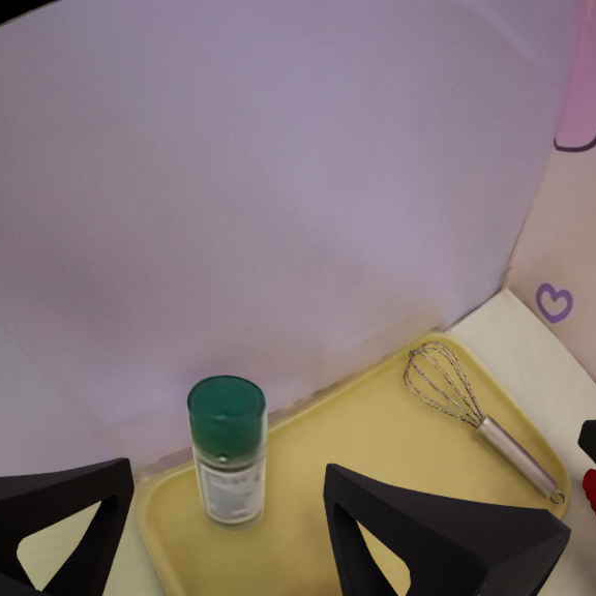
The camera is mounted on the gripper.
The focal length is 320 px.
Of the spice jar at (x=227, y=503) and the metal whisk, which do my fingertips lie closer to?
the spice jar
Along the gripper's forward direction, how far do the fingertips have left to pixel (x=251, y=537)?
6.0cm
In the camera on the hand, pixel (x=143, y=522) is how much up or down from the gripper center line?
down 8.1cm
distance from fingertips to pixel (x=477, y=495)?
20.4cm
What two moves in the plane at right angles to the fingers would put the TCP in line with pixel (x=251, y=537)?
right 0.8cm and down 9.1cm
